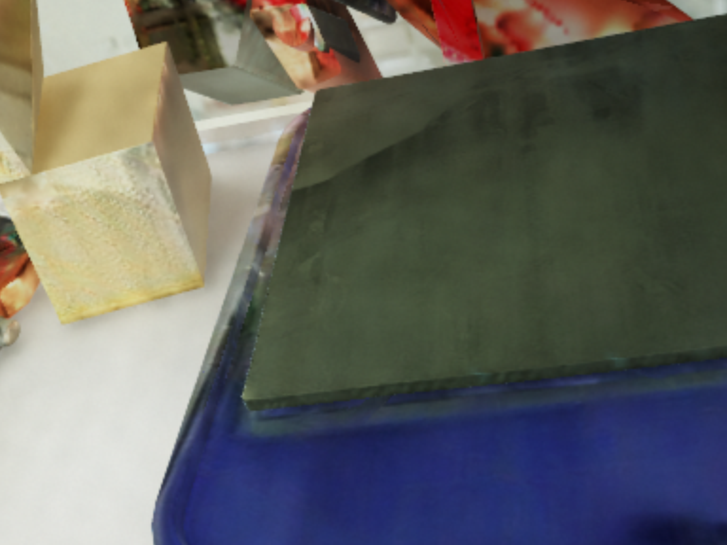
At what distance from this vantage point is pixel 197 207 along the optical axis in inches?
28.71

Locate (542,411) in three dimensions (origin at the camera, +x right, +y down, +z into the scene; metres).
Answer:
(0.078, 0.061, 0.490)

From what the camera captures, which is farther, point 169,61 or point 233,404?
point 169,61

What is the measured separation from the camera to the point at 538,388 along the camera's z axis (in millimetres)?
502

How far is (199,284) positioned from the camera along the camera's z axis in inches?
27.36

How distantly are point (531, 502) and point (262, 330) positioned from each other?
0.580ft

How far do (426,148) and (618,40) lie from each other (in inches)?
5.96

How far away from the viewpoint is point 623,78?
67.2 centimetres

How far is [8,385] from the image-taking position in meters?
0.667

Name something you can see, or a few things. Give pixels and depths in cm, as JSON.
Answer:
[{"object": "dark board", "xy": [540, 165], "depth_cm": 62.1}]

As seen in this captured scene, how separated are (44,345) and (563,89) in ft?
1.172

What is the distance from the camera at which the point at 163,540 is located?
472 millimetres

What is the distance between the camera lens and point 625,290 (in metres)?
0.520

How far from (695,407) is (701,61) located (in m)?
0.273

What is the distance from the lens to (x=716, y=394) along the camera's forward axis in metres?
0.474

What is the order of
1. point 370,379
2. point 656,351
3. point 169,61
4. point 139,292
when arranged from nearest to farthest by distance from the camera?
point 656,351 → point 370,379 → point 139,292 → point 169,61

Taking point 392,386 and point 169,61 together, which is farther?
point 169,61

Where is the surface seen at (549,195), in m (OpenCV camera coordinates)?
(0.099, -0.041, 0.595)
